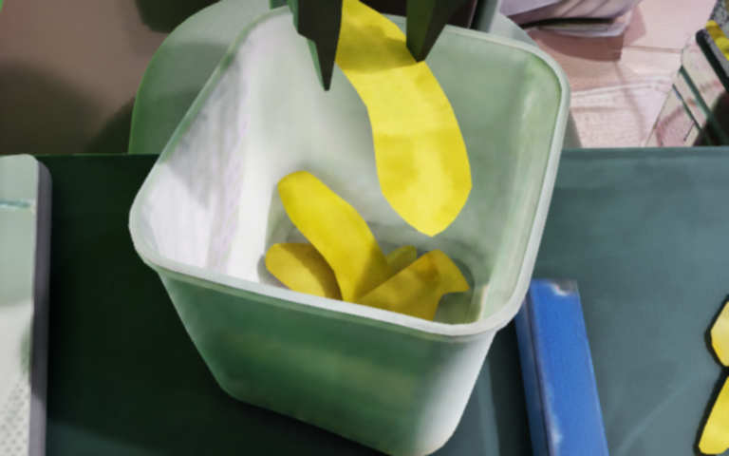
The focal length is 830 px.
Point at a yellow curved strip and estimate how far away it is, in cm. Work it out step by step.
Position in the image: (401, 104)
Edge pixels: (371, 124), (445, 97)
Span in the image = sqrt((445 - 371)**2 + (124 - 97)**2) = 79 px
Real span ~ 2.5 cm
Depth = focal length * real span / span in the image = 830 * 2.5 / 79 = 26.3 cm
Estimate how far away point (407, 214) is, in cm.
22.8
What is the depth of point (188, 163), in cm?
30.0
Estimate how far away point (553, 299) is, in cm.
38.1
